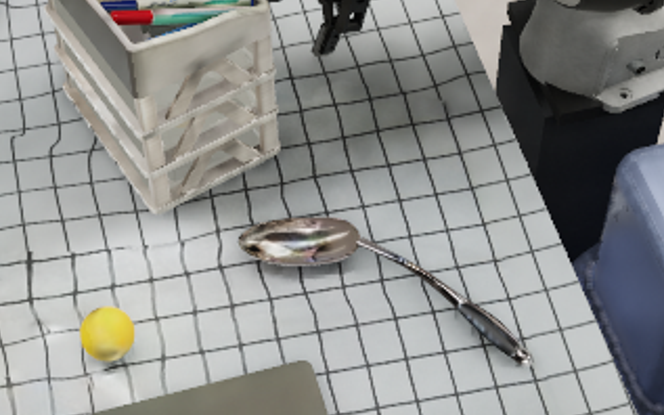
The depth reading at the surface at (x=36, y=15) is 6ft.
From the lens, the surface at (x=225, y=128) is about 5ft away.
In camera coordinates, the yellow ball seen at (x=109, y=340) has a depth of 5ft.
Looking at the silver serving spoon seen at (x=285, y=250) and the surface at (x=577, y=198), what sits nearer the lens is the silver serving spoon seen at (x=285, y=250).
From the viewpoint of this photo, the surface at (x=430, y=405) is 5ft away.
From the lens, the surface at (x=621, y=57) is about 5ft away.
